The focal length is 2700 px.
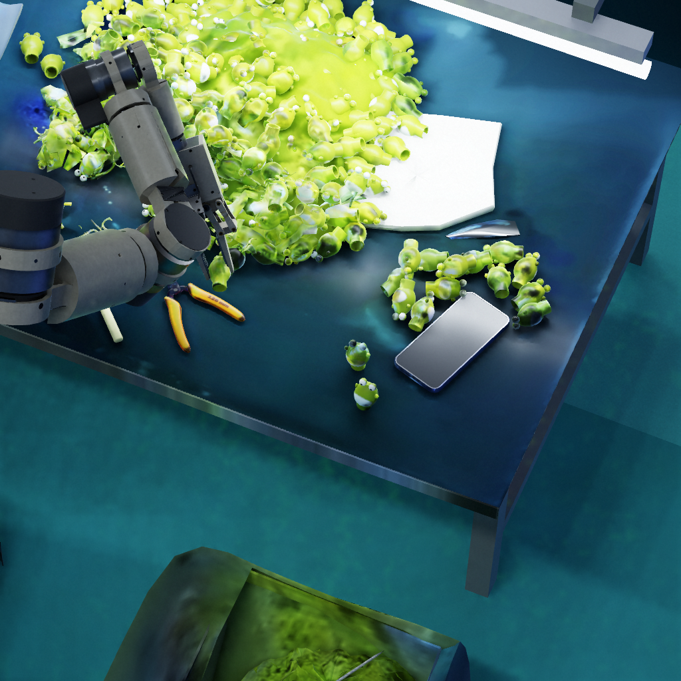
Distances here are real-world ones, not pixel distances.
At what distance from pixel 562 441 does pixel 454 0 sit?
113.1 centimetres

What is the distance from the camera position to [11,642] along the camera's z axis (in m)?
4.299

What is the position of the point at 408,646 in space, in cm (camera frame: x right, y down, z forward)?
(10.0, 45.4, 399.7)

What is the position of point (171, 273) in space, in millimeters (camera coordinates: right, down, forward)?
(-219, -87, 3512)

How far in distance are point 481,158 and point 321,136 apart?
0.241 metres

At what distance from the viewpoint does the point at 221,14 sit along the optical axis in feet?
13.314

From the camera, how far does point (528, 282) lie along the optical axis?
3799mm

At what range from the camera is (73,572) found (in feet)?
14.370

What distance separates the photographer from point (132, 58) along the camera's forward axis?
3571 mm

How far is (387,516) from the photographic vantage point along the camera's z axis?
4459mm

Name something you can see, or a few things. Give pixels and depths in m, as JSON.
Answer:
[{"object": "mobile phone", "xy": [430, 371], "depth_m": 3.711}]

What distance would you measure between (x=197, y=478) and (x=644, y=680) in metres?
0.813

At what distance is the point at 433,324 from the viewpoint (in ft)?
12.331

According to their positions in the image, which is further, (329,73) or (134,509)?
(134,509)

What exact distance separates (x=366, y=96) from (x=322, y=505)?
2.636ft

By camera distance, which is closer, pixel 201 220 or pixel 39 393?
pixel 201 220

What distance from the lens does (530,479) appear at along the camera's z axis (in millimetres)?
4510

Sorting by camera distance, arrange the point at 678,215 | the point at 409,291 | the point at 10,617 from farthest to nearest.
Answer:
the point at 678,215
the point at 10,617
the point at 409,291
